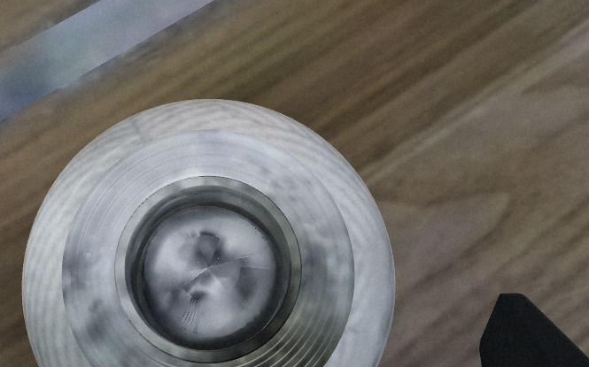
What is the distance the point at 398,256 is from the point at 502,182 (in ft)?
0.118

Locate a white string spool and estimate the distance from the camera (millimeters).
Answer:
[151, 262], 93 millimeters

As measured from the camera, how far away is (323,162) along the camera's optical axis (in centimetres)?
9.7

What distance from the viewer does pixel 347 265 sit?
9.2 cm

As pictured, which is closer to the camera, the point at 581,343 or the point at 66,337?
the point at 66,337

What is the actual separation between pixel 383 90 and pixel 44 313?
141 mm

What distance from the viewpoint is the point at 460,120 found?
0.211 metres

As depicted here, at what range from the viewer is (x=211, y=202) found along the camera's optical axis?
101 millimetres

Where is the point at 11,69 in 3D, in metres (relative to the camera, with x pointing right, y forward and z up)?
(-0.080, 0.202, 0.033)

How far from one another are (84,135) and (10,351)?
0.060 meters

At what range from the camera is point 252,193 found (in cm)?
9.3

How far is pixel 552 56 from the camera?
219 millimetres

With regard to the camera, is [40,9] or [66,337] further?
[40,9]

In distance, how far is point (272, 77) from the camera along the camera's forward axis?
0.686 ft

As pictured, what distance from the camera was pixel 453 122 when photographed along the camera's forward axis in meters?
0.211

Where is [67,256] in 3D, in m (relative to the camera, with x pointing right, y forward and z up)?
(-0.028, 0.089, -0.009)

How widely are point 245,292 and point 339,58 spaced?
0.431ft
